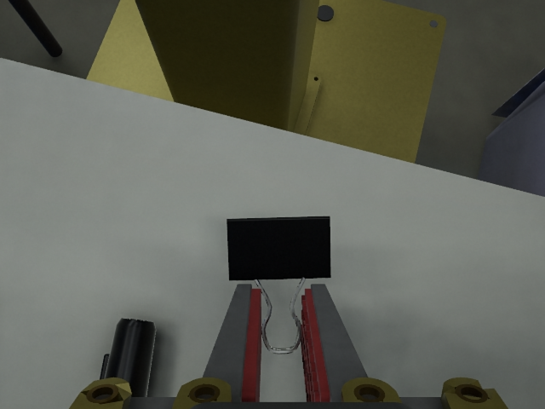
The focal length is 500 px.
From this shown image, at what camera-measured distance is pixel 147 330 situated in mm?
207

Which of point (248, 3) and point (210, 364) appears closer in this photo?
point (210, 364)

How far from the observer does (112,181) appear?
24.2 cm

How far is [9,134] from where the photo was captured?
9.76 inches

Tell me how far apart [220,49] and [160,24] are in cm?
5.5

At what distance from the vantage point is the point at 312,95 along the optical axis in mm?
736

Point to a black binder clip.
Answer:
[254, 250]

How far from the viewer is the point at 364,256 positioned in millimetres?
233

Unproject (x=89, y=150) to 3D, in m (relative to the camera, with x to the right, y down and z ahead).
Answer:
(-0.089, -0.026, 0.246)

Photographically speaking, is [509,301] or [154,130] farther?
[154,130]

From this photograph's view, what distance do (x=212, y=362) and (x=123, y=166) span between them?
150 millimetres

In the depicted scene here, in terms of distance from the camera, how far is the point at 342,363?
0.116 meters

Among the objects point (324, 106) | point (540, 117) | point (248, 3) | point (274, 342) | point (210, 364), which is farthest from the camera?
point (540, 117)

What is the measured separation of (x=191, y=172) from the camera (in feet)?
0.798

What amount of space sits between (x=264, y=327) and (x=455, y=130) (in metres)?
0.988

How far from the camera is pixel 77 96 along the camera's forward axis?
25.3 centimetres

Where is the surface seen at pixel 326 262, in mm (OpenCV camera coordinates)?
(18, 19, 168)

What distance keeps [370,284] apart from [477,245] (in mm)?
54
